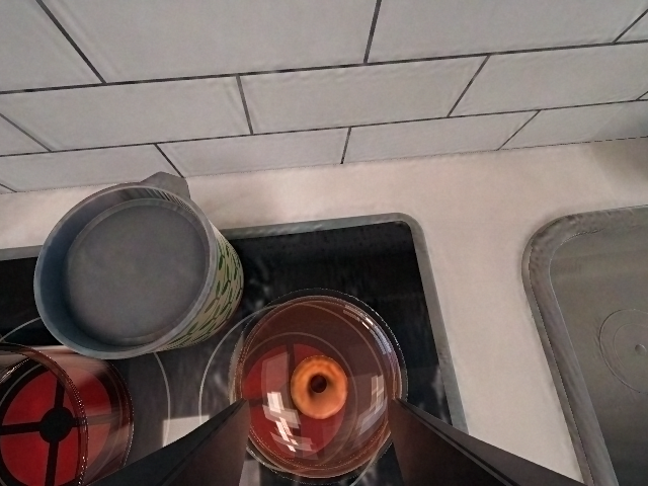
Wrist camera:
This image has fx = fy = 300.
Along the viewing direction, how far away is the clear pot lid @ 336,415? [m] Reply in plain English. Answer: Around 0.129 meters.
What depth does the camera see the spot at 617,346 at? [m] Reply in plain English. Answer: Estimated at 0.237 meters.
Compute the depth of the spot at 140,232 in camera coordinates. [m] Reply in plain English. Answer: 0.116 meters or so.
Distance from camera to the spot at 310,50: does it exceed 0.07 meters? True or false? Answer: True
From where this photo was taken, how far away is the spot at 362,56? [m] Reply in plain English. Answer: Its depth is about 0.113 meters.
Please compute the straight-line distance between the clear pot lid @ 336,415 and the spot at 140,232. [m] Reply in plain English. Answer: That's roughly 0.113 meters.
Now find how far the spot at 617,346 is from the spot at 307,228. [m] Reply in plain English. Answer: Estimated: 0.252 meters.
